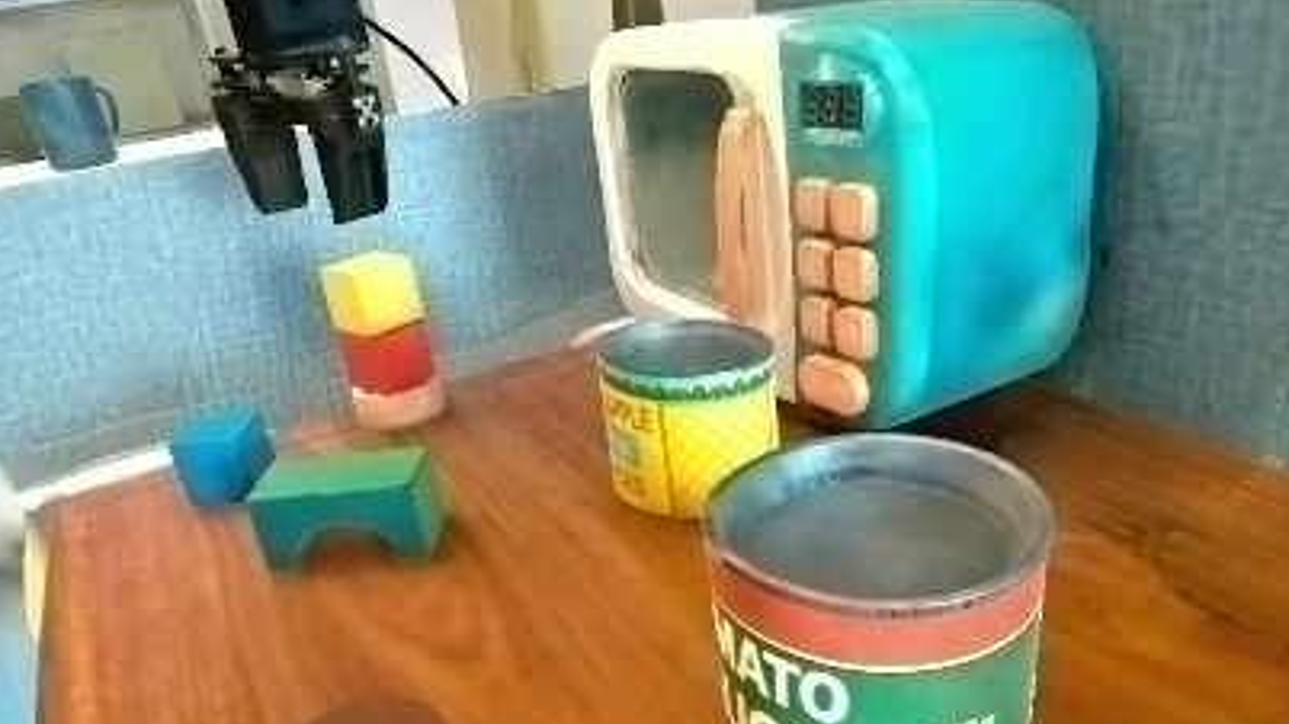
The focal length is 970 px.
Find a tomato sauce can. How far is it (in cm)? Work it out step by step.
Location: (880, 581)
Opposite edges: (722, 672), (1035, 672)
Apparent size = 1035 - 722 = 313 px
True size ≈ 6.1 cm
Distance from the camera = focal length * true size / apparent size = 970 * 6.1 / 313 = 18.9 cm
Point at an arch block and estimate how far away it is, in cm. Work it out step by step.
Location: (299, 488)
Opposite edges: (250, 518), (442, 500)
Apparent size = sqrt((442 - 250)^2 + (518 - 500)^2) = 193 px
True size ≈ 6.7 cm
Distance from the camera = focal length * true size / apparent size = 970 * 6.7 / 193 = 33.7 cm
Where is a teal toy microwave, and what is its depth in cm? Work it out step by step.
Location: (928, 145)
Opposite edges: (833, 6), (880, 428)
Apparent size = sqrt((880 - 833)^2 + (428 - 6)^2) = 425 px
True size ≈ 15.0 cm
Distance from the camera = focal length * true size / apparent size = 970 * 15.0 / 425 = 34.2 cm
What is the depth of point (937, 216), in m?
0.323
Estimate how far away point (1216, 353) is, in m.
0.352
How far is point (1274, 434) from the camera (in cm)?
34.3
